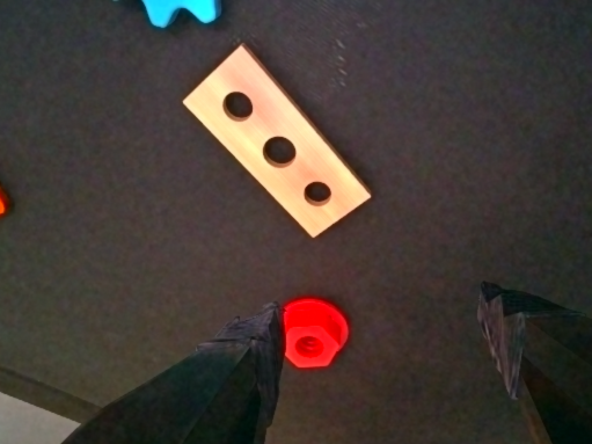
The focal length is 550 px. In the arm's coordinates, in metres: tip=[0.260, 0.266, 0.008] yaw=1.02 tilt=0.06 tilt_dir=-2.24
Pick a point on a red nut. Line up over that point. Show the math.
Red nut: at (326, 315)
Spot straight below the gripper: (375, 183)
Error right in the picture ≈ -0.025 m
Error up in the picture ≈ -0.061 m
Picture right, in the arm's axes = (cos(yaw), sin(yaw)) = (cos(1.02), sin(1.02)) = (0.523, 0.852)
Picture up, in the arm's axes = (-sin(yaw), cos(yaw)) = (-0.852, 0.523)
Move = error right × picture right + error up × picture up = -0.025 × (0.523, 0.852) + (-0.061) × (-0.852, 0.523) = (0.039, -0.053) m
New position = tip + move = (0.260, 0.266) + (0.039, -0.053) = (0.299, 0.213) m
Distance to move = √(0.039² + (-0.053)²) = 0.066 m
Lined up before the move (within 0.02 m)? 0.066 ≥ 0.02, so no
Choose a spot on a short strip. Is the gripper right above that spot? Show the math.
Short strip: at (283, 122)
Spot straight below the gripper: (375, 183)
Error right in the picture ≈ -0.031 m
Error up in the picture ≈ 0.028 m
Picture right, in the arm's axes = (cos(yaw), sin(yaw)) = (cos(1.02), sin(1.02)) = (0.523, 0.852)
Picture up, in the arm's axes = (-sin(yaw), cos(yaw)) = (-0.852, 0.523)
Move = error right × picture right + error up × picture up = -0.031 × (0.523, 0.852) + 0.028 × (-0.852, 0.523) = (-0.040, -0.012) m
New position = tip + move = (0.260, 0.266) + (-0.040, -0.012) = (0.220, 0.254) m
Distance to move = √((-0.040)² + (-0.012)²) = 0.042 m
Lined up (within 0.02 m)? 0.042 ≥ 0.02, so no
